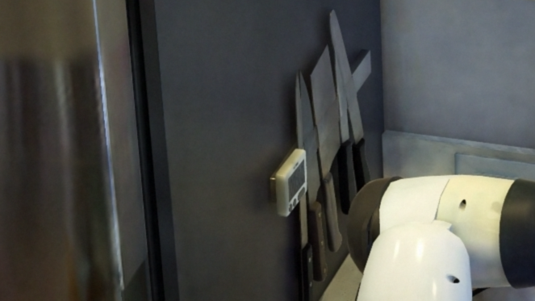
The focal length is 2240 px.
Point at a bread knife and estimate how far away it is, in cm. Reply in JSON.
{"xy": [361, 169], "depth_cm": 312.0}
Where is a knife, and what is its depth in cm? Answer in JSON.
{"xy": [303, 251], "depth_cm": 293.7}
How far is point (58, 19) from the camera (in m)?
2.333
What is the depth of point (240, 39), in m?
2.665
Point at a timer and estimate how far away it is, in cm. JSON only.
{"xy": [292, 184], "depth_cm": 282.6}
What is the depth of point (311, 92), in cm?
290.6
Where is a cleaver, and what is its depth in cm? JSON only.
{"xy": [325, 119], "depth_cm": 296.5}
